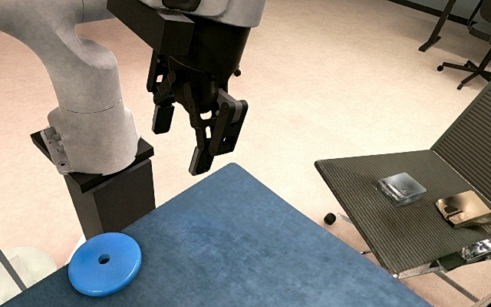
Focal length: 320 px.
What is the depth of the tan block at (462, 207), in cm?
113.5
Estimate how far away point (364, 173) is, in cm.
118.5
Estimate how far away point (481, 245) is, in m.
0.961
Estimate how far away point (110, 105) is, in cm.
57.7
